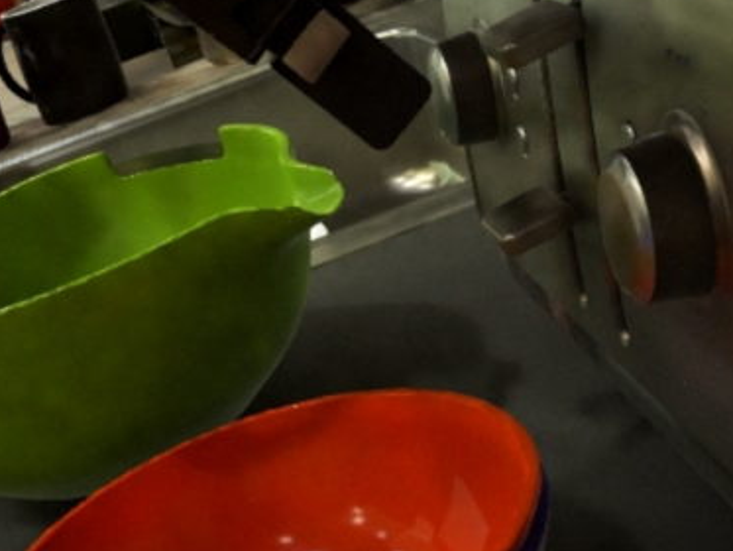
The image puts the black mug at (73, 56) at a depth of 123.2 cm.
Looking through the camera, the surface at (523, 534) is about 31.9 cm away.
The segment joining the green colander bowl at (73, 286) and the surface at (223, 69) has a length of 81.9 cm.
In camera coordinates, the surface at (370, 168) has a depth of 122.0 cm.
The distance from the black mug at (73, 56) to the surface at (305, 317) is 66.0 cm.
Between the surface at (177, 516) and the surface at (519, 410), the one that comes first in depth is the surface at (177, 516).
